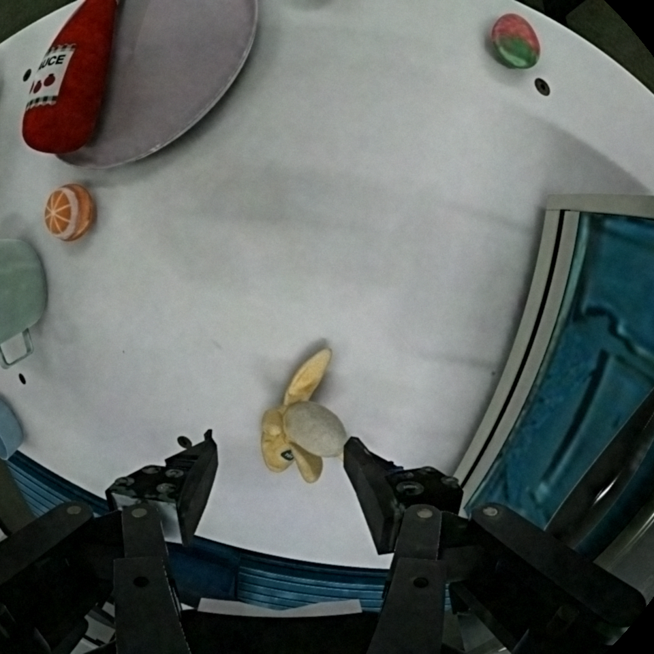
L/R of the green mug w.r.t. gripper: Left.
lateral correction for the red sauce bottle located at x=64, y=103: Left.
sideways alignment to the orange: Left 8.3 in.
